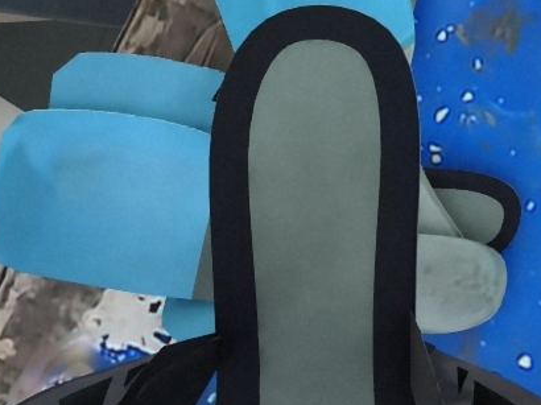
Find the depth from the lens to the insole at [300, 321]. 12 centimetres
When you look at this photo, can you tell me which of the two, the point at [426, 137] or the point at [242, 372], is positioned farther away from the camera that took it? the point at [426, 137]
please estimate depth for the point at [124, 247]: 23 centimetres
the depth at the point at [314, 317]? 12 centimetres
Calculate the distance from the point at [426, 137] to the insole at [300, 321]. 15 centimetres
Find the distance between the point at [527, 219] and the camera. 23 centimetres
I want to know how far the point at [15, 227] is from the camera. 21 centimetres
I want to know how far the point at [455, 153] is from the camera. 23 centimetres
